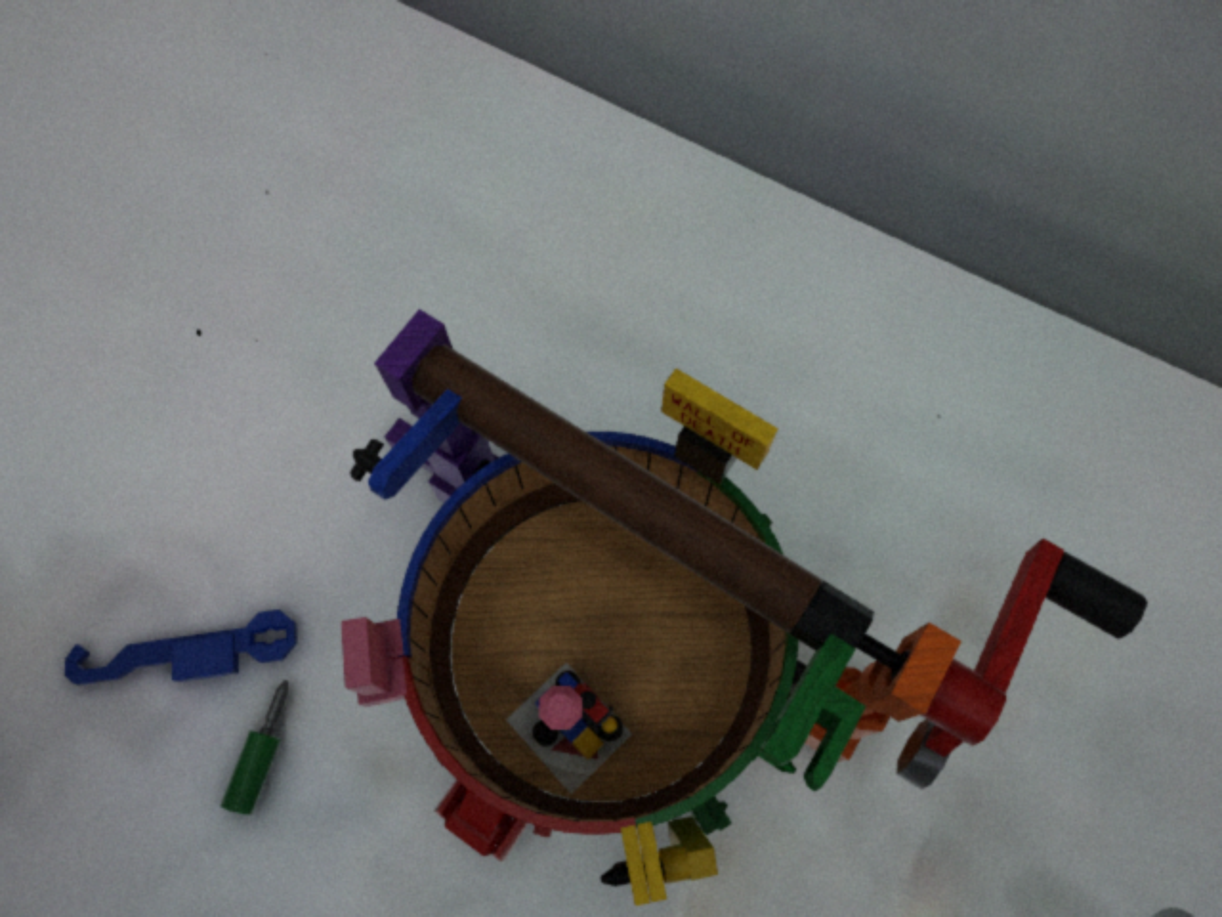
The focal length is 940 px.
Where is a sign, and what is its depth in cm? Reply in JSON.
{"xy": [730, 426], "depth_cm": 41.9}
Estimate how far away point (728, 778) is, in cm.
41.8
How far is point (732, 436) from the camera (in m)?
0.426
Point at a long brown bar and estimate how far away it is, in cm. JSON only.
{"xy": [573, 465], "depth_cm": 39.2}
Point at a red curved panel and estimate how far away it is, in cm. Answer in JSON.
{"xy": [472, 816], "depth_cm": 46.1}
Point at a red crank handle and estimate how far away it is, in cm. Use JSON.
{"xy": [976, 690], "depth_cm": 35.7}
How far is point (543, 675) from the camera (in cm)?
51.0
